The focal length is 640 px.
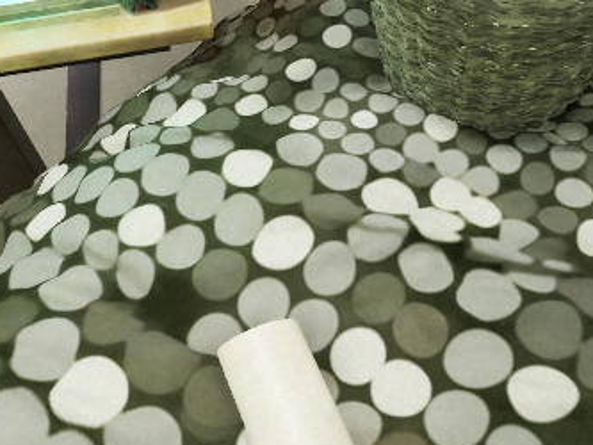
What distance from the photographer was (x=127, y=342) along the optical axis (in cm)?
47.6

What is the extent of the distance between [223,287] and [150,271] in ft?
0.203

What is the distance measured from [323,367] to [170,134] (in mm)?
252

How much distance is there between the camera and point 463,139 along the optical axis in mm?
573

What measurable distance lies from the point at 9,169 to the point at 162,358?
48.1 centimetres

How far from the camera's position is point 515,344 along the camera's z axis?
497 mm

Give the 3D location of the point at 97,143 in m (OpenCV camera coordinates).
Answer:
(-0.210, -0.083, 0.653)

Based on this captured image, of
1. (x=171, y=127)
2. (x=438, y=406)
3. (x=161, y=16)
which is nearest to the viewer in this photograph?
(x=438, y=406)

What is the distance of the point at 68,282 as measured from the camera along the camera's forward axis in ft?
1.703

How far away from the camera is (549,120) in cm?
61.1

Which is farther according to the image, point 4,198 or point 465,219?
point 4,198

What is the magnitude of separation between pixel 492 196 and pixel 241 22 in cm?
34.9

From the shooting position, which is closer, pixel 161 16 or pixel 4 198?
pixel 161 16

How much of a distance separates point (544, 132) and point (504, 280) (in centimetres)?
14.8

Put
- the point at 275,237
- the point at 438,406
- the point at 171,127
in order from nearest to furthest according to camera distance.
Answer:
the point at 438,406 → the point at 275,237 → the point at 171,127

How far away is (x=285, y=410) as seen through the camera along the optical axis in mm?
421

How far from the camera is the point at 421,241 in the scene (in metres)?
0.507

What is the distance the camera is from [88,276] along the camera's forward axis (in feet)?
1.707

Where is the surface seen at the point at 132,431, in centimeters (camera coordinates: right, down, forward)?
(-11.6, 14.7, 45.3)

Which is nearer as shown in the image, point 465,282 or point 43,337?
point 43,337

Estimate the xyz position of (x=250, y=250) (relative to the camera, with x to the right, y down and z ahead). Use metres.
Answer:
(-0.038, 0.021, 0.514)

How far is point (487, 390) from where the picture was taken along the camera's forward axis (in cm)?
47.7
